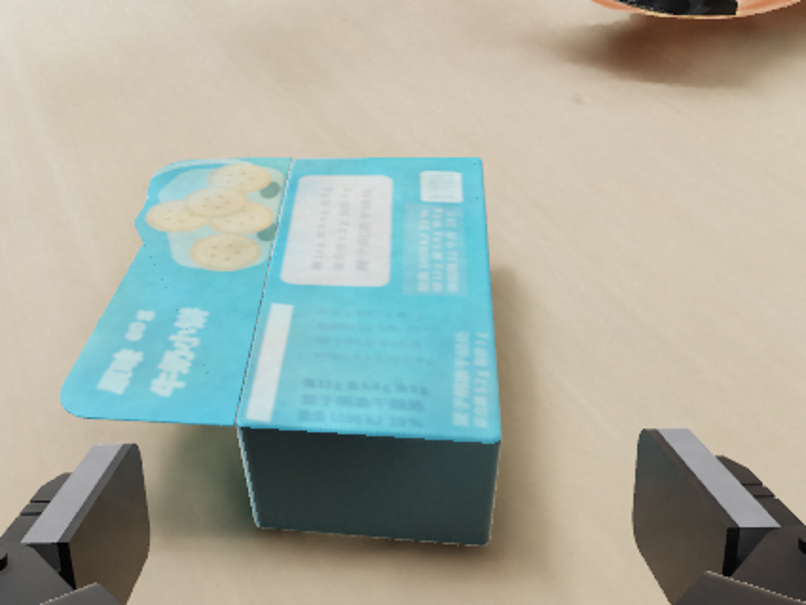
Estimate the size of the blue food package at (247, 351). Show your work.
Actual size ≈ 10.1 cm
Edges: (81, 351), (496, 351)
Size in pixels = 496 - 81 = 415 px
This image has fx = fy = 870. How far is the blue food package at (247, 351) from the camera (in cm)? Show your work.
Distance from the camera = focal length × actual size / size in pixels = 870 × 10.1 / 415 = 21.2 cm
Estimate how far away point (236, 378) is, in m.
0.204
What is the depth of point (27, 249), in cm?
31.7
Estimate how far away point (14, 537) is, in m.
0.125
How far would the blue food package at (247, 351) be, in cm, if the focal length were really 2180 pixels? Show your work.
Distance from the camera = focal length × actual size / size in pixels = 2180 × 10.1 / 415 = 53.1 cm
